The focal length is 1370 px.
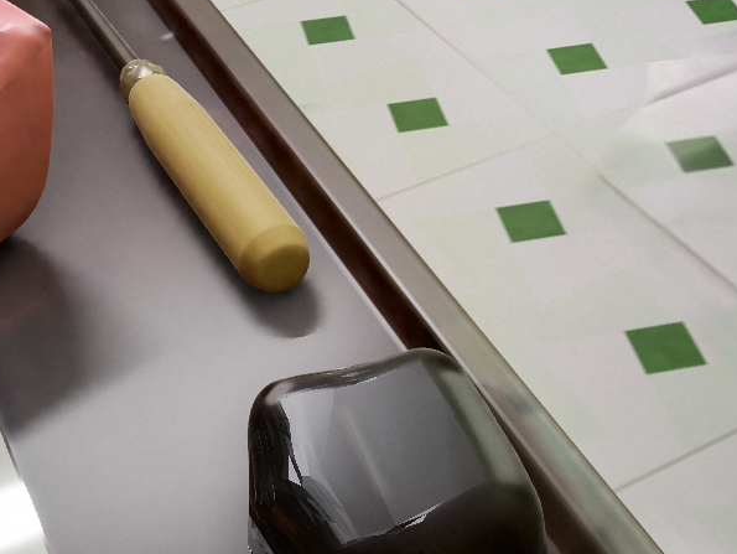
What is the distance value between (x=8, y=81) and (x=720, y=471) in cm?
62.7

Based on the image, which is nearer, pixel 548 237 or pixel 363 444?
pixel 363 444

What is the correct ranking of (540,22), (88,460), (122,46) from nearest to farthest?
(88,460) → (122,46) → (540,22)

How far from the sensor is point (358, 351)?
259 mm

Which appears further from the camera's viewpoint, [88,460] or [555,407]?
[555,407]

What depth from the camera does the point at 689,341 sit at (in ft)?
2.871

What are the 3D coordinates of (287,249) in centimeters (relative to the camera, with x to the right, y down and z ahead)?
(-1.5, -0.5, 26.2)

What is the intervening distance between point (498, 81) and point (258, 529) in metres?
0.923

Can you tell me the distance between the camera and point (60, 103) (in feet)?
1.058

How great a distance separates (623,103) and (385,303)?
0.843 meters

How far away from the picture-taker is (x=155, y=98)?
298mm

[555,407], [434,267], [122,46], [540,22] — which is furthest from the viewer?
[540,22]

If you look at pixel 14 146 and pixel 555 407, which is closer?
pixel 14 146

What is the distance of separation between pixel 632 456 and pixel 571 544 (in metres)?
0.598

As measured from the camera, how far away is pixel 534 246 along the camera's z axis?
0.947 meters

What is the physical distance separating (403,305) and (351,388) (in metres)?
0.048

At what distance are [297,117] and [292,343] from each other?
0.067 metres

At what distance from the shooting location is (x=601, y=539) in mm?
218

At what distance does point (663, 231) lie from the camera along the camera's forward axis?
957mm

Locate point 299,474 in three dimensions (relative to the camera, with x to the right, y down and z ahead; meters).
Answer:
(-0.010, 0.029, 0.204)

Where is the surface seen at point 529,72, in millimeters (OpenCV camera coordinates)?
(131, -166, 1109)

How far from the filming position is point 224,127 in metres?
0.314

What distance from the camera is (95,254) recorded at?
28.1 cm
